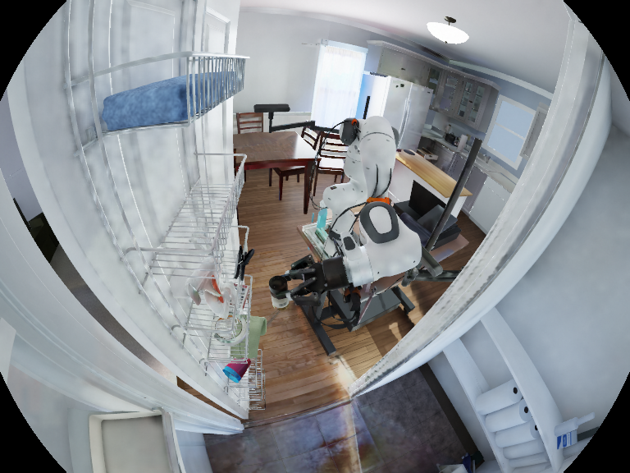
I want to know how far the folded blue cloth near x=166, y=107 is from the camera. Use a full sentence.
The estimated depth of the folded blue cloth near x=166, y=107 from the camera is 5.9 in.
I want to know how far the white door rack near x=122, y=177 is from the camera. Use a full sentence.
The estimated depth of the white door rack near x=122, y=177 from the camera is 8.3 in.
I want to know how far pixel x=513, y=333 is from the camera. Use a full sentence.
The estimated depth of pixel x=513, y=333 from the camera is 35.4 in.
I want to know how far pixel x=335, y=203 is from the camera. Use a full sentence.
The estimated depth of pixel x=335, y=203 from the camera is 38.4 in.
